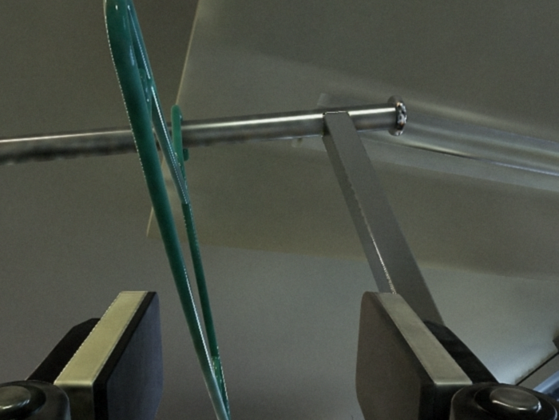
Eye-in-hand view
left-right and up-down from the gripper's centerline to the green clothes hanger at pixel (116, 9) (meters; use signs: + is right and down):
(-0.051, -0.080)
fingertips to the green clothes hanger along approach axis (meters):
0.115
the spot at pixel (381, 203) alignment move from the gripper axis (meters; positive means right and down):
(0.098, 0.023)
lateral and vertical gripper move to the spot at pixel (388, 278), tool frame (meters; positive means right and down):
(0.091, 0.065)
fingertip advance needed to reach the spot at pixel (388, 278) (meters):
0.243
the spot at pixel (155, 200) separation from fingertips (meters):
0.164
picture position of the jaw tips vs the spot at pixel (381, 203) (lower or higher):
lower
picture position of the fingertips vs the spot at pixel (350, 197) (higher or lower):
lower
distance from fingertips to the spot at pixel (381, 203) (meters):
0.320
